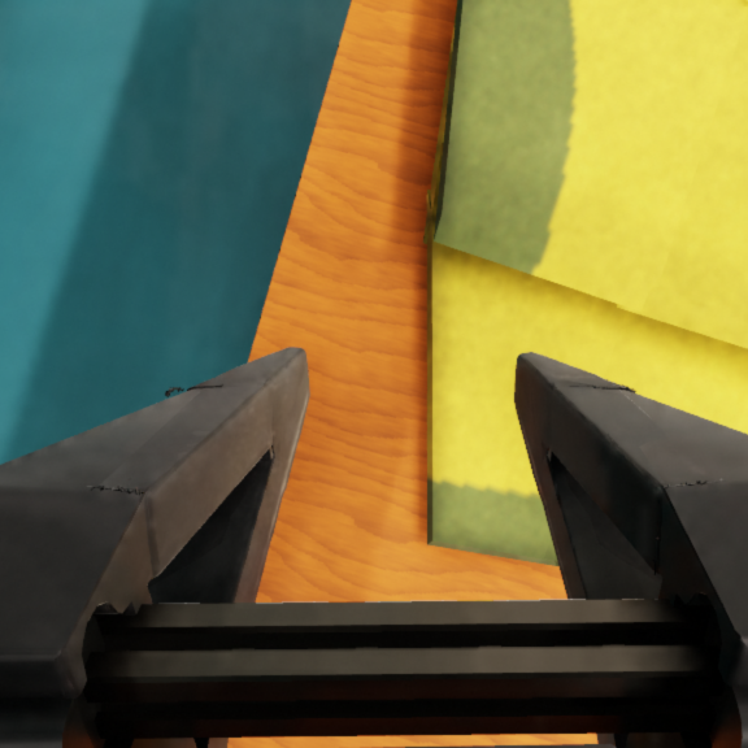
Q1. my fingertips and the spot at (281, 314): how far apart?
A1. approximately 4.7 centimetres

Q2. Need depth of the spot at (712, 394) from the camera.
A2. approximately 19.3 centimetres

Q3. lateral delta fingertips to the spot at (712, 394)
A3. right: 6.4 centimetres

